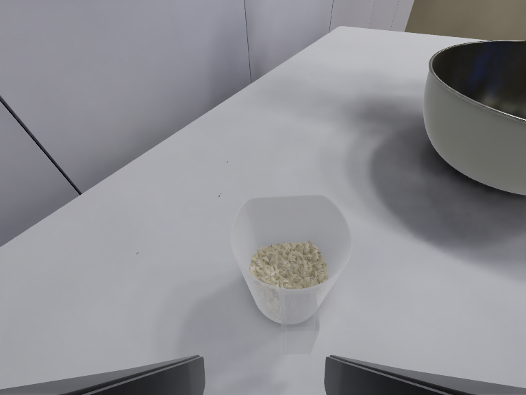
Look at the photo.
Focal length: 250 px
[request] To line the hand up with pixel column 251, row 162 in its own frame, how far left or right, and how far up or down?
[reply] Left by 15 mm, then up by 45 mm
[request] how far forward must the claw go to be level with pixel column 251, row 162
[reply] 244 mm
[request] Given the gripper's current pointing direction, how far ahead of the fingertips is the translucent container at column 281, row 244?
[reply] 114 mm
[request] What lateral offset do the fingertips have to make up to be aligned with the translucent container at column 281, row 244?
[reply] Right by 14 mm
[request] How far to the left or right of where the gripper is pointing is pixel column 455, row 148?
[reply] Right by 183 mm
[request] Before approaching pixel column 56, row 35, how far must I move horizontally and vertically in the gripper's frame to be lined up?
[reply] Left by 219 mm, then up by 180 mm
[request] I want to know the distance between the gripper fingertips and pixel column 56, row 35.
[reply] 365 mm
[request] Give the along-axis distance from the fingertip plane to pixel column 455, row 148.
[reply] 175 mm
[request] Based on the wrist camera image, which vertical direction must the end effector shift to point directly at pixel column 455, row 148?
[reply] Up
